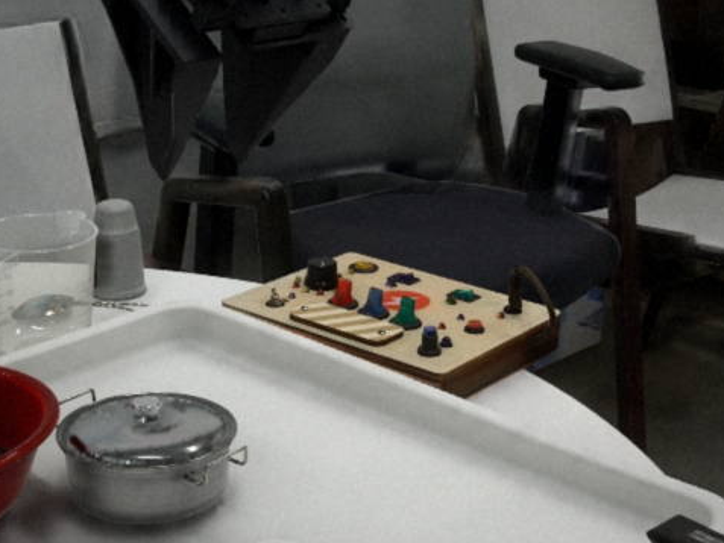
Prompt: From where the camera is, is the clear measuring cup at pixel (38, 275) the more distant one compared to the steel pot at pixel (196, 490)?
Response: Yes

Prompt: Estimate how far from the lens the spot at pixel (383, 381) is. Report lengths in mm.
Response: 904 millimetres

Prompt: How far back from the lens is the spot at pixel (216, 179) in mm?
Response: 1859 millimetres

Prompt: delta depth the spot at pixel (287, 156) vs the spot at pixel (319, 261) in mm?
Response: 1141 millimetres

